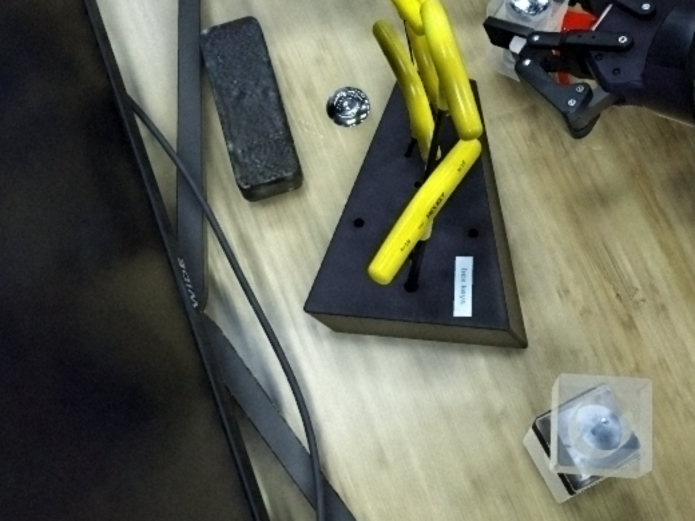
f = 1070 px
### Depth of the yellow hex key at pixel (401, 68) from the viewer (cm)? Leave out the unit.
63.6

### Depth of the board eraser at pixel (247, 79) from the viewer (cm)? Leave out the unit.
75.0

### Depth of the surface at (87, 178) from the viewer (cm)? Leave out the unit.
58.6

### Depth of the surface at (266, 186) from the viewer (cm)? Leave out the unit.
73.2

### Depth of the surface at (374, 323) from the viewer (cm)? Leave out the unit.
68.9

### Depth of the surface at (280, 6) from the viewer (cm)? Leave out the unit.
79.9

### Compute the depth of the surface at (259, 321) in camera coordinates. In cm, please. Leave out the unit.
70.9

